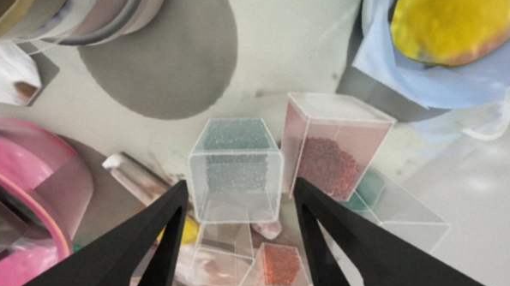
Would you need to slide right to line up with the orange bead container located at [278, 265]? (Y/N)

Y

Operator question: is point [443, 37] to the gripper's left in this view? (Y/N)

N

From fingertips to the teal bead container located at [229, 137], what's the distance? Reply in plain English.

The distance from the fingertips to the teal bead container located at [229, 137] is 0.031m.

Tool tip moves 0.009m along its heading. Still short of the orange bead container located at [278, 265] afterwards? (Y/N)

Y

How deep is point [443, 37] relative to the fingertips, in the gripper's pointing direction? Reply in plain English.

The along-axis distance from the fingertips to point [443, 37] works out to 0.043m.

